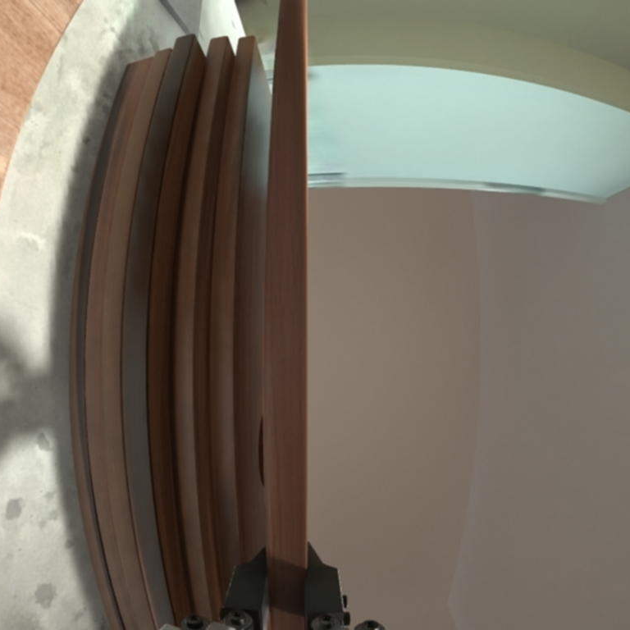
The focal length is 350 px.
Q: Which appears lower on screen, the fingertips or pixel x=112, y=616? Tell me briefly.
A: In the shot, pixel x=112, y=616 appears lower than the fingertips.
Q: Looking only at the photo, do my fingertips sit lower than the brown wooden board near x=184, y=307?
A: Yes.
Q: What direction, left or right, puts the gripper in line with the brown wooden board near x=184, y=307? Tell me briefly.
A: The brown wooden board near x=184, y=307? left.
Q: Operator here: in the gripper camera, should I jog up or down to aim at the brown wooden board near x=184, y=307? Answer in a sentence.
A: Nudge it up.
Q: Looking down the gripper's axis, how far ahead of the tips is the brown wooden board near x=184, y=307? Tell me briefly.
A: About 0.7 in, forward only.
